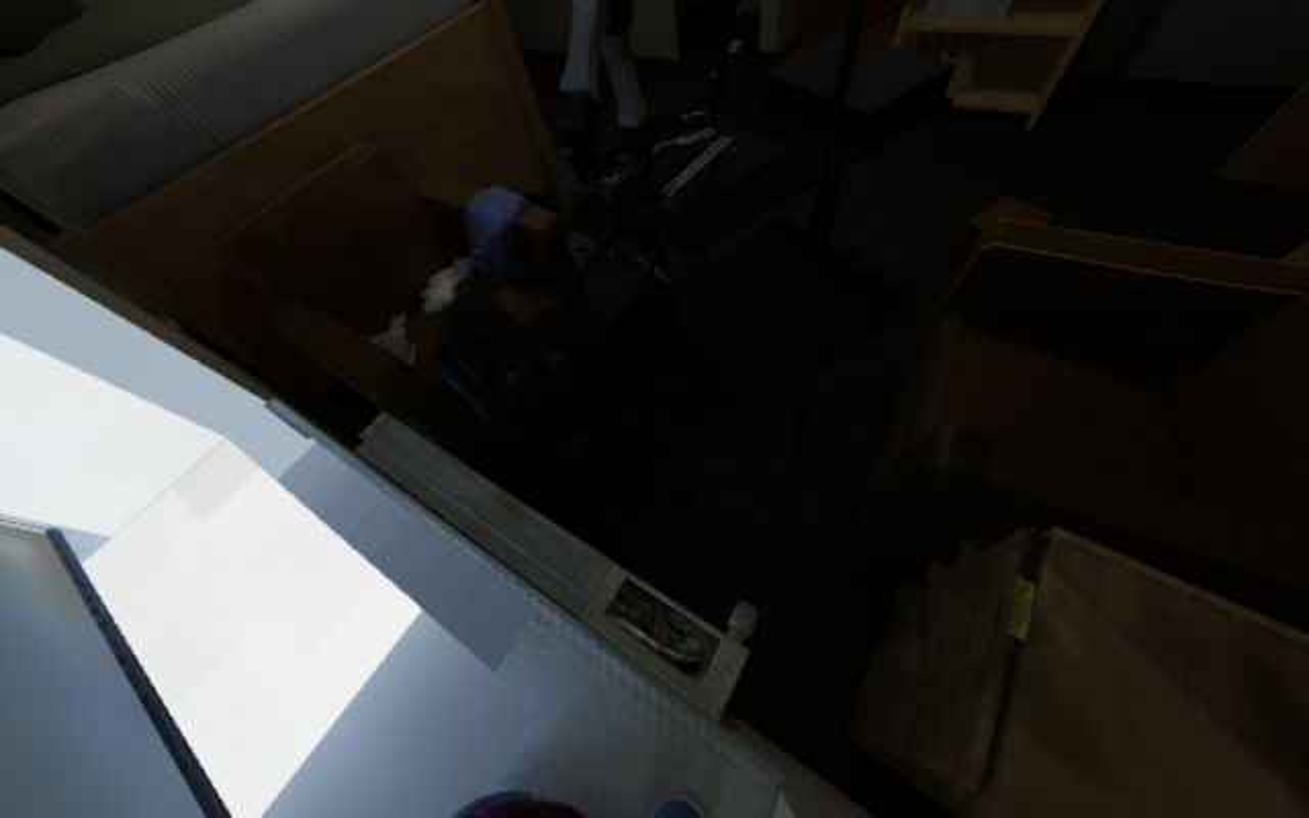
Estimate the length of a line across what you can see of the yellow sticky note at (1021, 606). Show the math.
Actual span ≈ 8.1 cm
Endpoints: (1016, 635), (1026, 581)
Span in pixels = √((1026 − 1016)² + (635 − 581)²) = 55 px
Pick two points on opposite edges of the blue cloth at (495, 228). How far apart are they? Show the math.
Actual span ≈ 28.7 cm
Endpoints: (489, 274), (501, 188)
Span in pixels = √((501 − 489)² + (274 − 188)²) = 87 px
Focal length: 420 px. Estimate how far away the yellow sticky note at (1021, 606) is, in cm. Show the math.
Distance = focal length × actual span / span in pixels = 420 × 8.1 / 55 = 61.9 cm
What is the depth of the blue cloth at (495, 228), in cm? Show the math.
Distance = focal length × actual span / span in pixels = 420 × 28.7 / 87 = 138.6 cm
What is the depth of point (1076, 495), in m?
0.72
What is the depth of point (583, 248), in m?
2.26
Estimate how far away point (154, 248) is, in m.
1.19
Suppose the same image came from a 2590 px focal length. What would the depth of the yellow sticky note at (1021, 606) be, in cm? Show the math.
Distance = focal length × actual span / span in pixels = 2590 × 8.1 / 55 = 381.4 cm
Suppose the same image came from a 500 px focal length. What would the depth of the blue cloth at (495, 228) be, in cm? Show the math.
Distance = focal length × actual span / span in pixels = 500 × 28.7 / 87 = 164.9 cm
